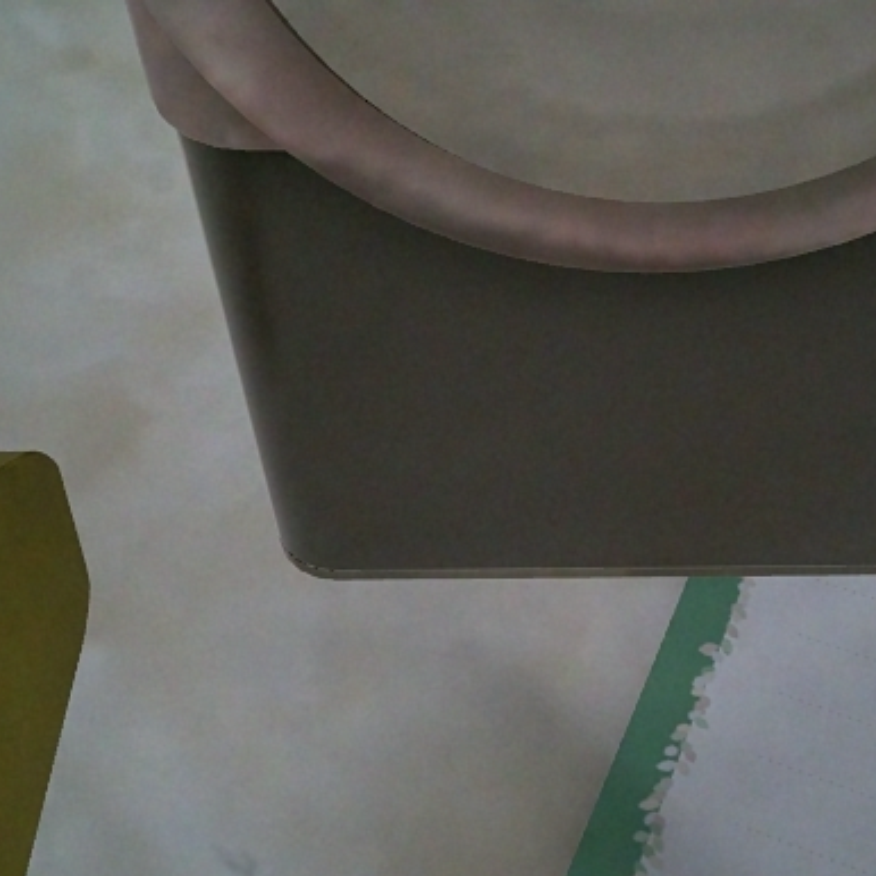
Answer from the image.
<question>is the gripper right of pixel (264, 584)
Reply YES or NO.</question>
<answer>YES</answer>
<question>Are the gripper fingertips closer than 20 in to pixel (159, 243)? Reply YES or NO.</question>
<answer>YES</answer>
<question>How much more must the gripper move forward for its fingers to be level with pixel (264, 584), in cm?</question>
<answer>Approximately 9.0 cm.</answer>
